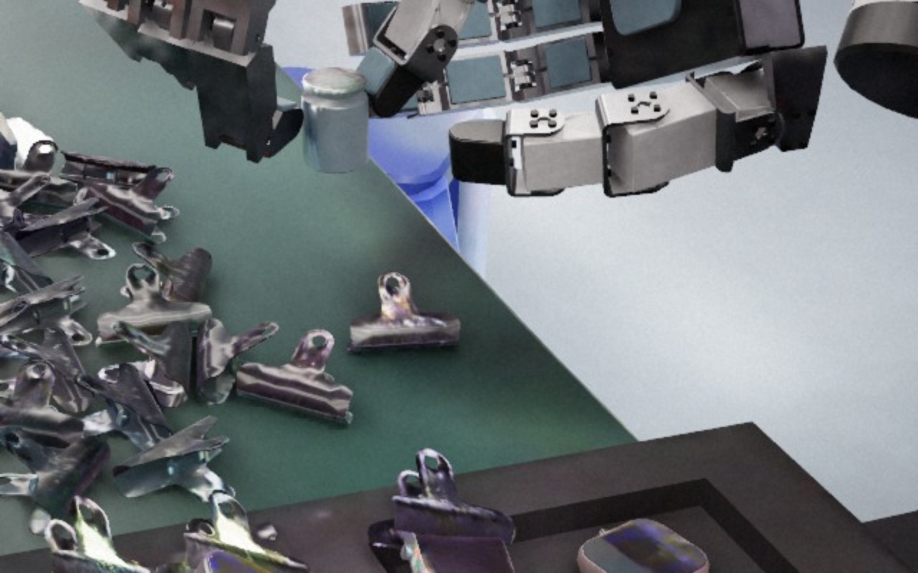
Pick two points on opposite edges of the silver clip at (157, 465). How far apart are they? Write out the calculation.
Real size ~ 4.2 cm
Edges: (112, 470), (212, 459)
Apparent size = sqrt((212 - 112)**2 + (470 - 459)**2) = 101 px
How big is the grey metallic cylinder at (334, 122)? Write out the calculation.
Real size ~ 4.8 cm
Edges: (334, 67), (334, 173)
Apparent size = 173 - 67 = 106 px
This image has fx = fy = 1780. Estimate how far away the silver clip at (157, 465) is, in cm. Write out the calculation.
Depth = focal length * real size / apparent size = 1780 * 4.2 / 101 = 74.0 cm
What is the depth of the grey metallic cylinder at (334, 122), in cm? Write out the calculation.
Depth = focal length * real size / apparent size = 1780 * 4.8 / 106 = 80.6 cm
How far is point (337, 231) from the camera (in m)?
0.963
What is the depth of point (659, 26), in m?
0.825
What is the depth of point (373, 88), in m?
0.804
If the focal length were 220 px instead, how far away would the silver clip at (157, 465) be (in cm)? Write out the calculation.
Depth = focal length * real size / apparent size = 220 * 4.2 / 101 = 9.1 cm
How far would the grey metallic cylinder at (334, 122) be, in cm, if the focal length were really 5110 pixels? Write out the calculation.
Depth = focal length * real size / apparent size = 5110 * 4.8 / 106 = 231.4 cm
